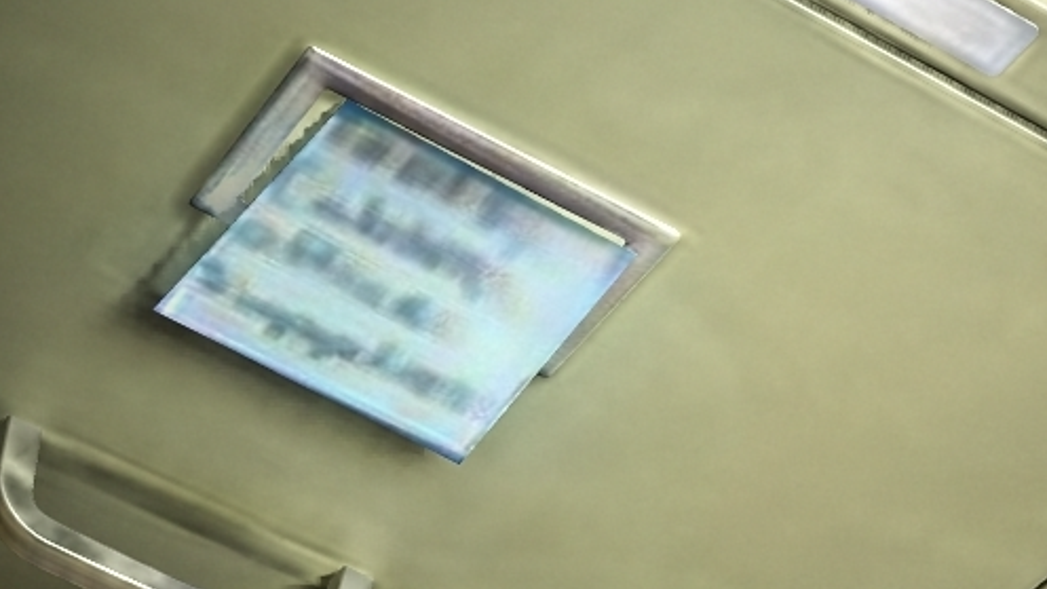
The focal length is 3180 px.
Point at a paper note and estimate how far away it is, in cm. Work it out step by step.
Position in the image: (484, 298)
Opposite edges: (251, 204), (546, 362)
Size in pixels = √((546 - 251)² + (362 - 204)²) = 335 px
True size ≈ 7.4 cm
Distance = focal length · true size / size in pixels = 3180 · 7.4 / 335 = 70.2 cm
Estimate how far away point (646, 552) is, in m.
0.739
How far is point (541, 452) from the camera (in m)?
0.717
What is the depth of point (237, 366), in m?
0.704
